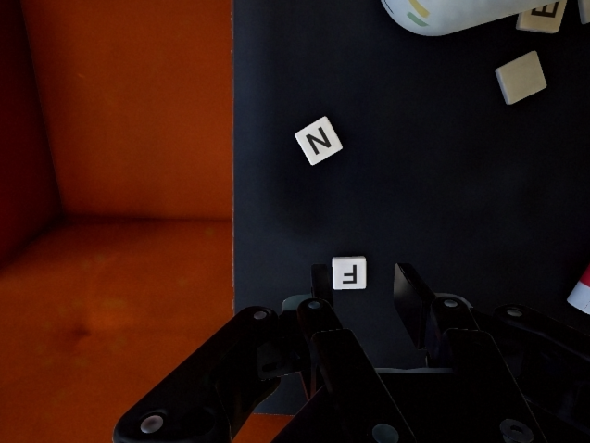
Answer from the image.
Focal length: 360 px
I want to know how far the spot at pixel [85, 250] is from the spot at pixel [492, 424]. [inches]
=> 24.9 in
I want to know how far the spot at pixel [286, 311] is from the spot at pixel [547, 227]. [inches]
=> 6.2 in
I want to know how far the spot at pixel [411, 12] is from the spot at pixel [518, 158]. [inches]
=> 3.8 in
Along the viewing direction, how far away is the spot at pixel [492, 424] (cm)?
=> 7.1 cm
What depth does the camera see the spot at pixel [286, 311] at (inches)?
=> 5.1 in
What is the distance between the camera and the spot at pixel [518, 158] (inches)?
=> 7.4 in
